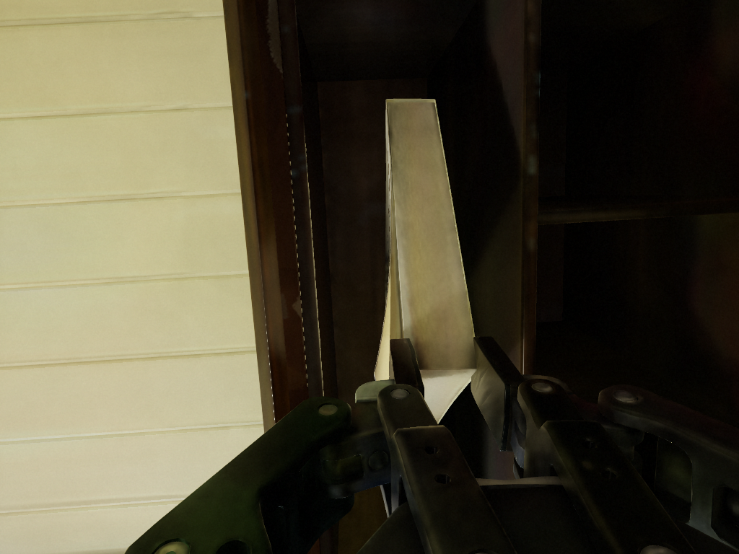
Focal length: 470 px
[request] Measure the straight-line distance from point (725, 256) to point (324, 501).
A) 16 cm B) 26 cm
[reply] B)
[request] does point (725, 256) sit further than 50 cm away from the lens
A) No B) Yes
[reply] A)
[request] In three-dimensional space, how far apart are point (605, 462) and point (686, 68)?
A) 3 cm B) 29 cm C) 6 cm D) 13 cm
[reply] B)
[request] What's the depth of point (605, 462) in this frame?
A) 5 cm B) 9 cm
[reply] B)
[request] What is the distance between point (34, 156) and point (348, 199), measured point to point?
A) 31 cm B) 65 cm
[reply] A)
